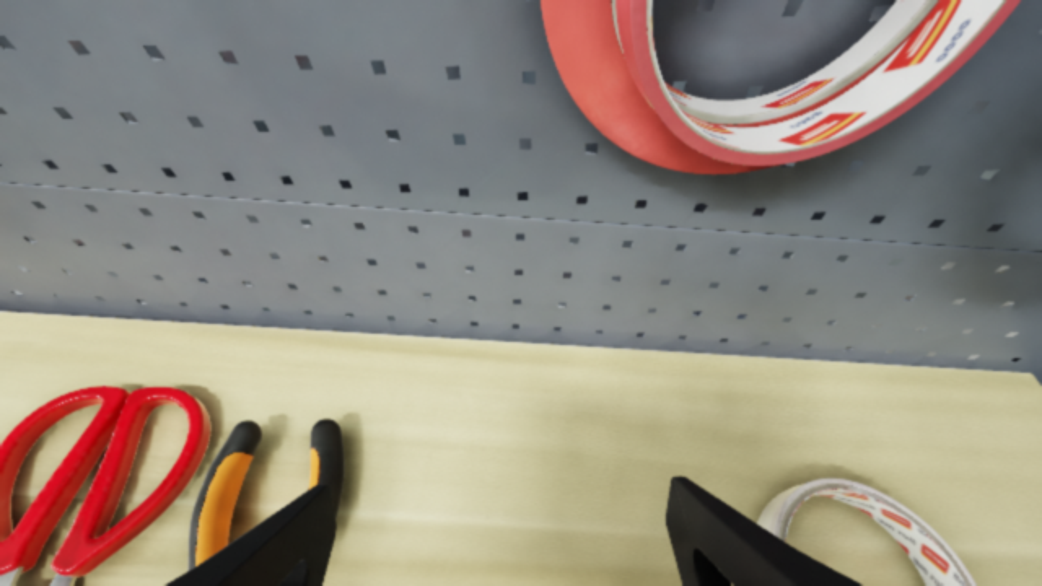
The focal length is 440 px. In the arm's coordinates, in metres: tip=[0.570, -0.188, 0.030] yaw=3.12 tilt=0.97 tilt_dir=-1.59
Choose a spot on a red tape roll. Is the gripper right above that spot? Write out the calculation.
Red tape roll: at (958, 21)
Where the gripper would land: (502, 556)
Error right in the picture ~ 0.104 m
Error up in the picture ~ 0.085 m
Picture right, in the arm's axes = (cos(yaw), sin(yaw)) = (cos(3.12), sin(3.12)) = (-1.000, 0.022)
Picture up, in the arm's axes = (-sin(yaw), cos(yaw)) = (-0.022, -1.000)
Move = error right * picture right + error up * picture up = 0.104 * (-1.000, 0.022) + 0.085 * (-0.022, -1.000) = (-0.106, -0.083) m
Target = tip + move = (0.570, -0.188) + (-0.106, -0.083) = (0.464, -0.271) m
Distance to move = sqrt((-0.106)**2 + (-0.083)**2) = 0.135 m
Lined up (within 0.02 m)? 0.135 >= 0.02, so no
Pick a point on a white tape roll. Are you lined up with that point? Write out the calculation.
White tape roll: at (920, 542)
Where the gripper would land: (502, 556)
Error right in the picture ~ 0.180 m
Error up in the picture ~ -0.001 m
Picture right, in the arm's axes = (cos(yaw), sin(yaw)) = (cos(3.12), sin(3.12)) = (-1.000, 0.022)
Picture up, in the arm's axes = (-sin(yaw), cos(yaw)) = (-0.022, -1.000)
Move = error right * picture right + error up * picture up = 0.180 * (-1.000, 0.022) + (-0.001) * (-0.022, -1.000) = (-0.180, 0.005) m
Target = tip + move = (0.570, -0.188) + (-0.180, 0.005) = (0.390, -0.183) m
Distance to move = sqrt((-0.180)**2 + 0.005**2) = 0.180 m
Lined up (within 0.02 m)? 0.180 >= 0.02, so no
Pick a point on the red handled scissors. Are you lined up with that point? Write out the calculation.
Red handled scissors: at (98, 508)
Where the gripper would land: (502, 556)
Error right in the picture ~ -0.174 m
Error up in the picture ~ 0.021 m
Picture right, in the arm's axes = (cos(yaw), sin(yaw)) = (cos(3.12), sin(3.12)) = (-1.000, 0.022)
Picture up, in the arm's axes = (-sin(yaw), cos(yaw)) = (-0.022, -1.000)
Move = error right * picture right + error up * picture up = -0.174 * (-1.000, 0.022) + 0.021 * (-0.022, -1.000) = (0.174, -0.025) m
Target = tip + move = (0.570, -0.188) + (0.174, -0.025) = (0.744, -0.213) m
Distance to move = sqrt(0.174**2 + (-0.025)**2) = 0.176 m
Lined up (within 0.02 m)? 0.176 >= 0.02, so no
